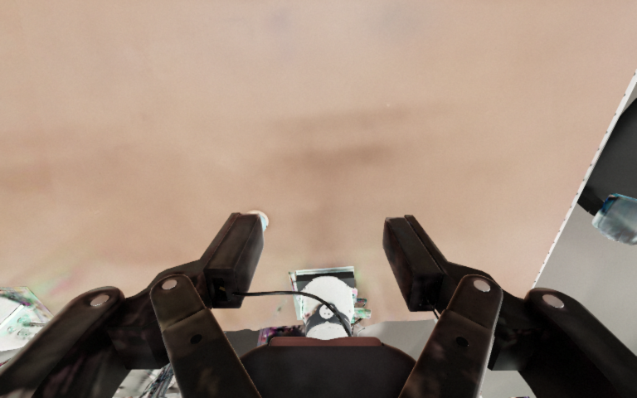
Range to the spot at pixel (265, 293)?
Looking through the camera, the spot at pixel (265, 293) is about 0.092 meters away.

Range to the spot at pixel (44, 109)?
Looking through the camera, the spot at pixel (44, 109) is about 0.524 meters away.

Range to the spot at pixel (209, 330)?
Looking through the camera, the spot at pixel (209, 330) is about 0.062 meters away.

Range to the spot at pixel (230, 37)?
Looking through the camera, the spot at pixel (230, 37) is about 0.466 meters away.

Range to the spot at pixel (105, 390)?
Looking through the camera, the spot at pixel (105, 390) is about 0.071 meters away.

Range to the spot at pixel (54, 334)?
Looking through the camera, the spot at pixel (54, 334) is about 0.064 meters away.

